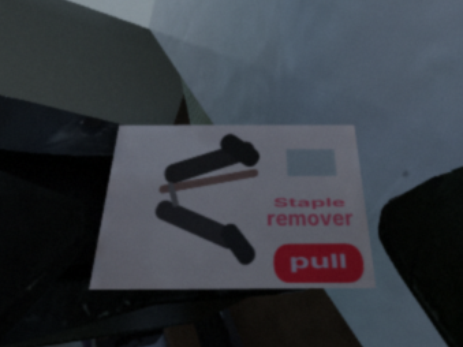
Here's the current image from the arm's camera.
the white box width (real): 36 mm
